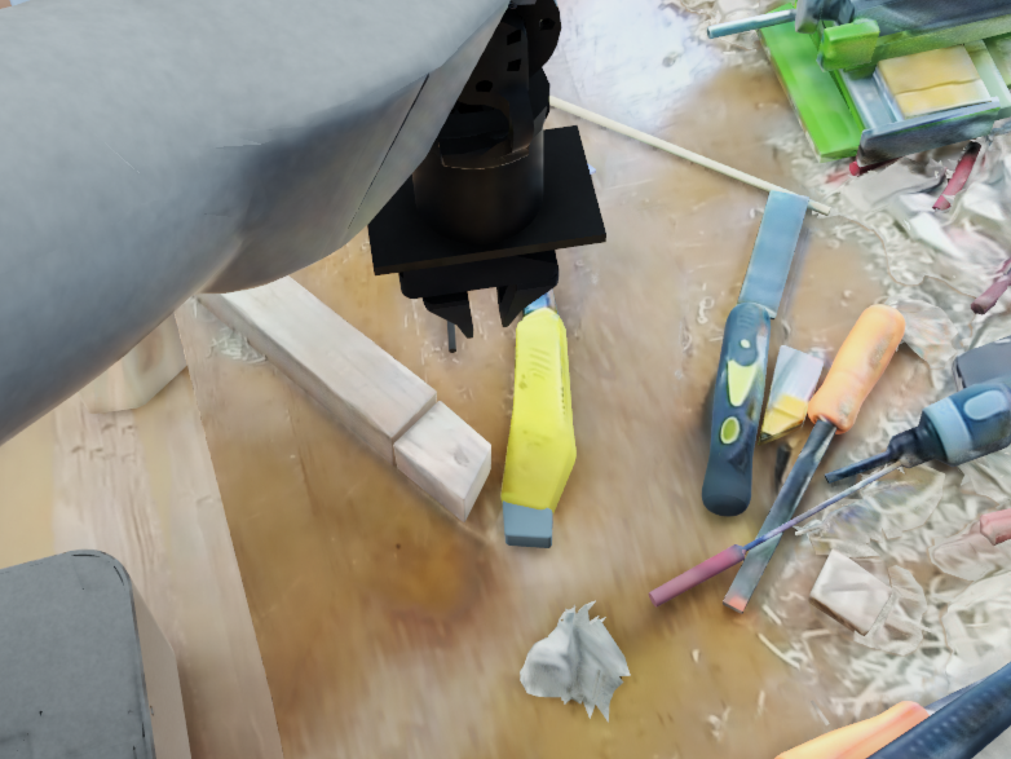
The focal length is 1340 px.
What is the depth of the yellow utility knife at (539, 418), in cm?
73.7
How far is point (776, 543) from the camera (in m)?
0.681
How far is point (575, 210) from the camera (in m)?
0.592
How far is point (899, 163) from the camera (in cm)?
82.6
